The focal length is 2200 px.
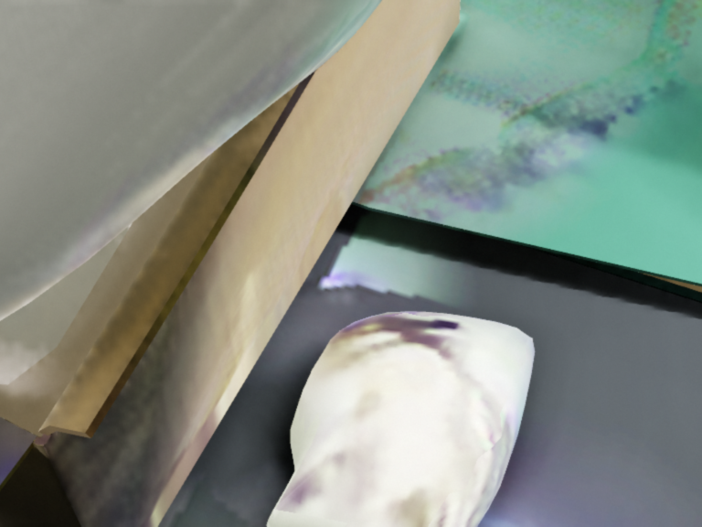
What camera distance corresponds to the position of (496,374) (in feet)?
2.751

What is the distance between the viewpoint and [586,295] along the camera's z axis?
35.39 inches

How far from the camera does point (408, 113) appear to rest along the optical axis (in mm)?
922

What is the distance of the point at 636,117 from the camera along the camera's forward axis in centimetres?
91.9

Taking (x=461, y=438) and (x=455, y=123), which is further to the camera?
(x=455, y=123)

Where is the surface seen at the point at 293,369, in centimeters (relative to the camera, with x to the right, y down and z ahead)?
(-2.3, 4.3, 88.5)

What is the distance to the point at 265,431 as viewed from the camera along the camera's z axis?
87.1 centimetres

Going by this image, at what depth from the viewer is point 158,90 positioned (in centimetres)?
57.1

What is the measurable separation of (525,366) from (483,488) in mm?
54

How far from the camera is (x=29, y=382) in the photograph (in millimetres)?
730

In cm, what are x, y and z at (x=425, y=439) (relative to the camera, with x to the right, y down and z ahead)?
(2.8, 6.6, 82.0)

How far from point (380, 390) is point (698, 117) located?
7.65 inches

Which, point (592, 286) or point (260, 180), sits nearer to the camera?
point (260, 180)

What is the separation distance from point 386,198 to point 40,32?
36.1cm

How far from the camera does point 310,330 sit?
2.931 feet

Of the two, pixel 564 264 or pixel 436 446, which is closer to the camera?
pixel 436 446
